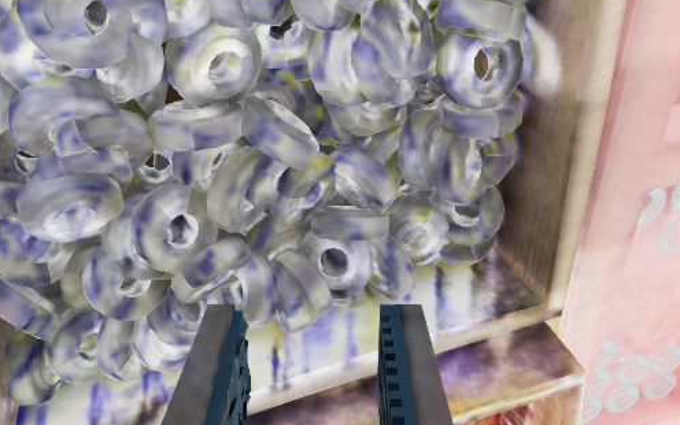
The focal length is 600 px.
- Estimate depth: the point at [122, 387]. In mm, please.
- about 165mm
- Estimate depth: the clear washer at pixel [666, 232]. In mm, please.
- about 216mm
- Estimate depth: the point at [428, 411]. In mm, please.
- about 101mm
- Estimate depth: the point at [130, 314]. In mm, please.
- about 153mm
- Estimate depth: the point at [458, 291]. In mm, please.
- about 183mm
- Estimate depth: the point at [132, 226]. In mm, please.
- about 144mm
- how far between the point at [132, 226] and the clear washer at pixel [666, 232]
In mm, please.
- about 183mm
